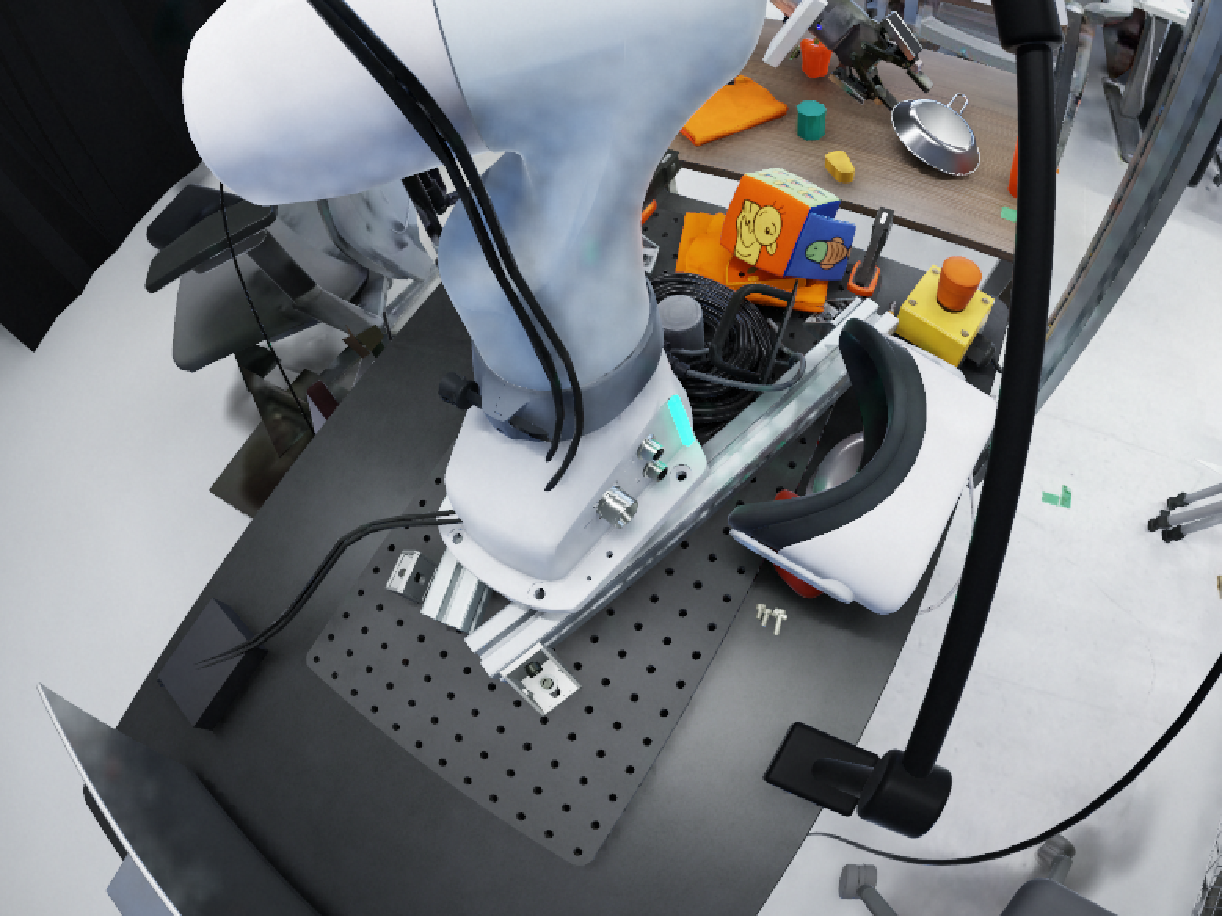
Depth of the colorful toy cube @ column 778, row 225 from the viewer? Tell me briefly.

The colorful toy cube @ column 778, row 225 has a depth from the camera of 56.4 cm.

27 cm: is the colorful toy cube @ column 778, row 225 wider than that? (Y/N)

N

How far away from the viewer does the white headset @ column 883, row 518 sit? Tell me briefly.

From the lens, the white headset @ column 883, row 518 is about 36.5 cm away.

